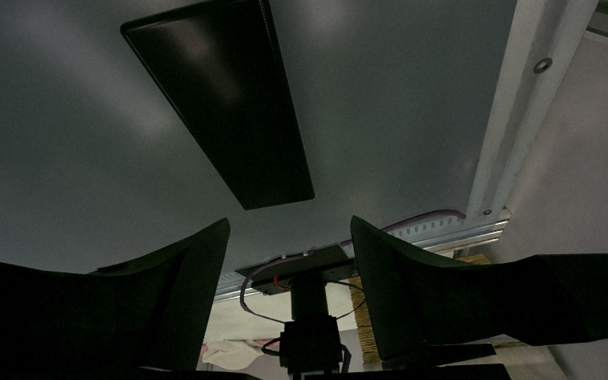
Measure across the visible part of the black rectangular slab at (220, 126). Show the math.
True size ≈ 14.2 cm
Endpoints: (191, 4), (239, 203)
Size in pixels = √((239 − 191)² + (203 − 4)²) = 205 px
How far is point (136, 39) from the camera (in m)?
0.11
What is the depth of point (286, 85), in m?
0.13
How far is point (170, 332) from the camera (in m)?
0.08
